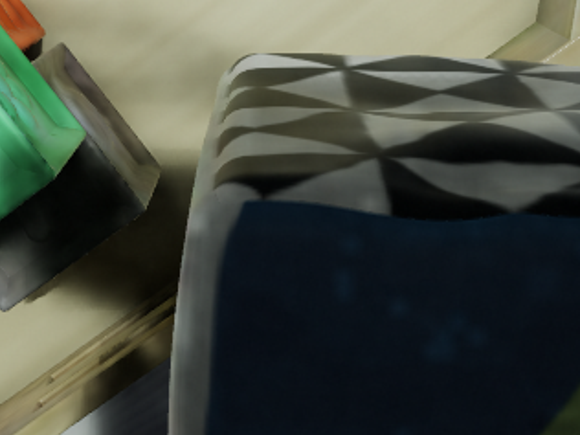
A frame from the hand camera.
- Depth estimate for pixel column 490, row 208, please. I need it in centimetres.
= 12.6
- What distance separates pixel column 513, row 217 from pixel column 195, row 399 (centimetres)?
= 3.8
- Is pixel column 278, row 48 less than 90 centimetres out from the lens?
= yes
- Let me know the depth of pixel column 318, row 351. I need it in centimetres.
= 12.5
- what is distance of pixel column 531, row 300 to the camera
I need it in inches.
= 4.9
